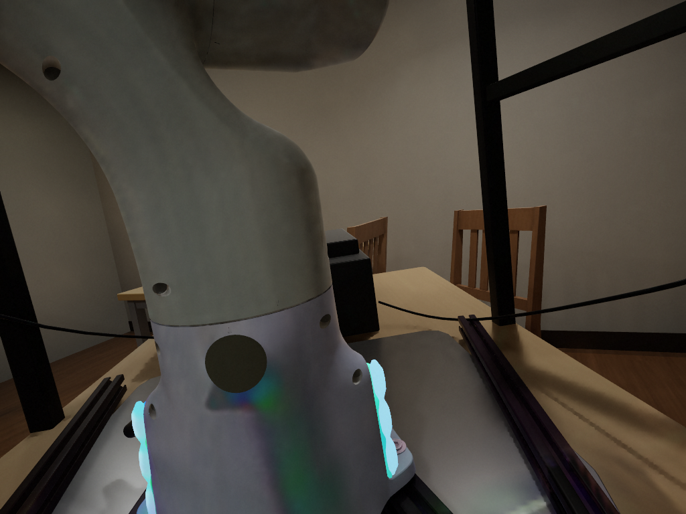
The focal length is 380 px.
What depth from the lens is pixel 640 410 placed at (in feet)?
1.166

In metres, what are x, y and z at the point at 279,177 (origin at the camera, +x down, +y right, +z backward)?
(-0.039, -0.032, -0.188)

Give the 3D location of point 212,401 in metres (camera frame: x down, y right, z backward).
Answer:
(0.073, -0.066, -0.190)

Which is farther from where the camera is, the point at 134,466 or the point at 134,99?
the point at 134,466

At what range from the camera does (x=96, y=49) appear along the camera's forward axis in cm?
15.3

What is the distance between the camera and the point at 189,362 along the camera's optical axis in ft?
0.624

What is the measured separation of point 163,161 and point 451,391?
36.6 centimetres

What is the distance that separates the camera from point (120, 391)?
0.510m

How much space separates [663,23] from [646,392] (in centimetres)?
184.9

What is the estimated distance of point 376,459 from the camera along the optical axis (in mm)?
235

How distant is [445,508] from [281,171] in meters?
0.225

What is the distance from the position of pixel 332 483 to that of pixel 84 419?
1.136 feet

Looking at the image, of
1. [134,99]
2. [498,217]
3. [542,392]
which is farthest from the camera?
[498,217]

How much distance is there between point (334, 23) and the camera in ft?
0.716

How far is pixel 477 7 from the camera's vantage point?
1.735 ft

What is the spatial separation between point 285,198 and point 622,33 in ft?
1.358

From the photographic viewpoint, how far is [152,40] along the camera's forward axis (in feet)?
0.506

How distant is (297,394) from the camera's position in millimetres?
199

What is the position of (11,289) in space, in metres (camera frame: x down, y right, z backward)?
(0.038, -0.390, -0.445)

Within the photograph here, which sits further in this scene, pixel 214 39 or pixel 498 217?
pixel 498 217

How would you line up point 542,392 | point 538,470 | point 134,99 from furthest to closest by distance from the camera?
point 542,392 > point 538,470 > point 134,99

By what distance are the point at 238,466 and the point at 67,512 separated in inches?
9.29

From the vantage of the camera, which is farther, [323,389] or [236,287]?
[323,389]
